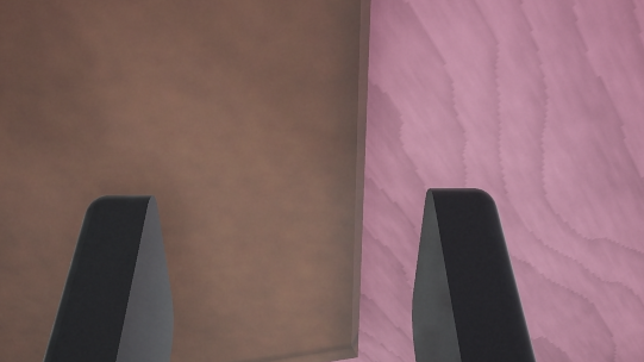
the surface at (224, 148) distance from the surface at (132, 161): 1.2 centimetres
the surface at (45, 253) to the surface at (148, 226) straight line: 4.0 centimetres
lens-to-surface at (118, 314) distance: 6.9 centimetres
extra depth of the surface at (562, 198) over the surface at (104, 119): 2.1 centimetres
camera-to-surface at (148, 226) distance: 8.0 centimetres
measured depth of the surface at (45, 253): 11.3 centimetres
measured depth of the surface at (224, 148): 10.1 centimetres
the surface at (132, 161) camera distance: 10.2 centimetres
